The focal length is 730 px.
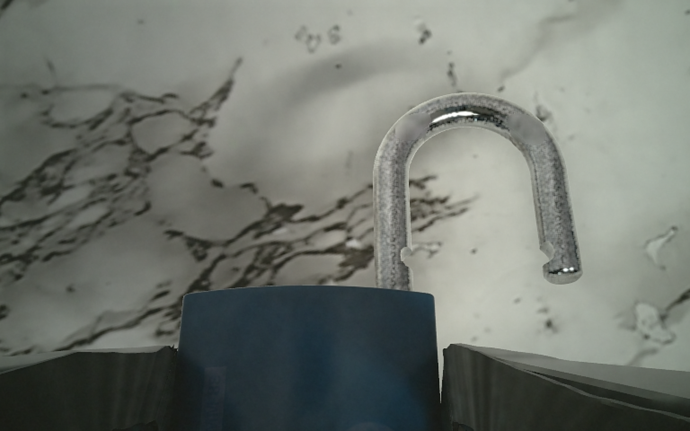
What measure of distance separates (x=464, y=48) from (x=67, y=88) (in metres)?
0.087

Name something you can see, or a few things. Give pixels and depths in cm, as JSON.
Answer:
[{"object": "blue padlock", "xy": [388, 378], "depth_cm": 10.1}]

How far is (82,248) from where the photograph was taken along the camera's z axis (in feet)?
0.505

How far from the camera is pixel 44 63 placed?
0.160 m

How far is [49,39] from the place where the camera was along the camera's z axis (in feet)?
0.527

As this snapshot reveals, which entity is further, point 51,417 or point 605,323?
point 605,323

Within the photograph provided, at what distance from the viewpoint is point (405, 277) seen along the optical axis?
112 mm

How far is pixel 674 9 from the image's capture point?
0.538 feet

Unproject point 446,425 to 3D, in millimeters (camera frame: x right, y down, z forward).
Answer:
(14, 29, 102)

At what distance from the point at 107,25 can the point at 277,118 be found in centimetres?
4.3

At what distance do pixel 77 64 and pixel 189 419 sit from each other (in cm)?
9.3

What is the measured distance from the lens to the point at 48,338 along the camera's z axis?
0.151m

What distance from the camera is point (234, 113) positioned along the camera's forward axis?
15.9cm

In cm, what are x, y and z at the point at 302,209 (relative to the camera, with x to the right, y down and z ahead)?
(-0.9, -0.1, 15.6)

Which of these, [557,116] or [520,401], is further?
[557,116]

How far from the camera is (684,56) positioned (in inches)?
6.39

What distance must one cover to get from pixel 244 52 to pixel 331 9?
0.071ft
